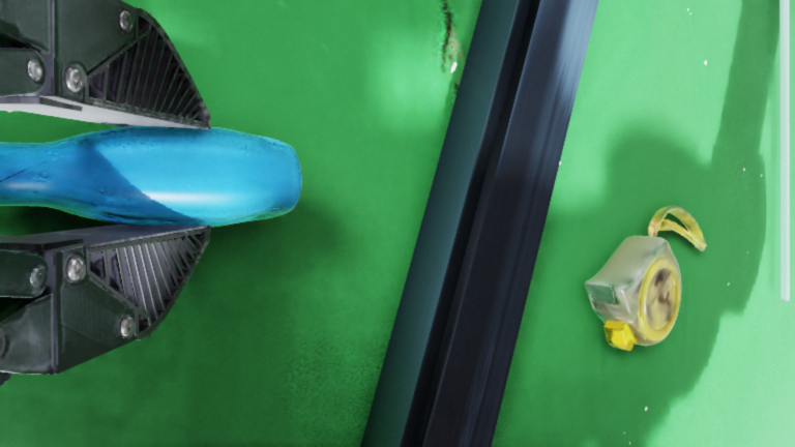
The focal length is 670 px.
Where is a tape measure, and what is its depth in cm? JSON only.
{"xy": [637, 273], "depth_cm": 38.6}
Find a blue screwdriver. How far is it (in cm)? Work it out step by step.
Position in the image: (180, 188)
Edges: (150, 225), (151, 126)
Size in the image = √((151 − 150)² + (225 − 126)²) = 99 px
Actual size ≈ 2.8 cm
Depth = focal length × actual size / size in the image = 670 × 2.8 / 99 = 18.9 cm
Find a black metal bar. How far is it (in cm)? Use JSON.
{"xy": [465, 416], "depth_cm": 28.7}
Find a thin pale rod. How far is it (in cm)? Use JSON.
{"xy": [784, 128], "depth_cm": 57.1}
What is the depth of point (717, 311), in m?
0.528
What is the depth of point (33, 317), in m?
0.122
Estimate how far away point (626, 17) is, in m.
0.410
